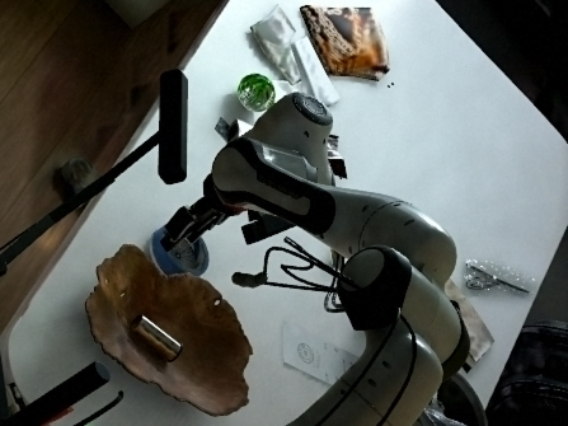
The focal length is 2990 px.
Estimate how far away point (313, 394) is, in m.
4.685
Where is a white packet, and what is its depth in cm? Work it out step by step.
Pixel: (320, 85)
Endpoints: (297, 40), (331, 105)
Apparent size = sqrt((331 - 297)^2 + (105 - 40)^2) = 73 px
Physical size: about 12.5 cm
Distance = focal length * physical size / apparent size = 2990 * 12.5 / 73 = 512.0 cm
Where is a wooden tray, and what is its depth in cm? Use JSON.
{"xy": [210, 380], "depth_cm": 449.1}
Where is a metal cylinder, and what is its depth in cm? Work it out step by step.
Pixel: (175, 349)
Endpoints: (133, 320), (178, 355)
Apparent size = sqrt((178 - 133)^2 + (355 - 320)^2) = 57 px
Physical size: about 8.6 cm
Distance = focal length * physical size / apparent size = 2990 * 8.6 / 57 = 451.1 cm
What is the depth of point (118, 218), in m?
4.575
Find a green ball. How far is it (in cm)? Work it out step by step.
Pixel: (257, 90)
Endpoints: (237, 92), (275, 92)
Apparent size = 275 - 237 = 38 px
Physical size: about 6.2 cm
Distance = focal length * physical size / apparent size = 2990 * 6.2 / 38 = 487.8 cm
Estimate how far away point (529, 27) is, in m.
6.044
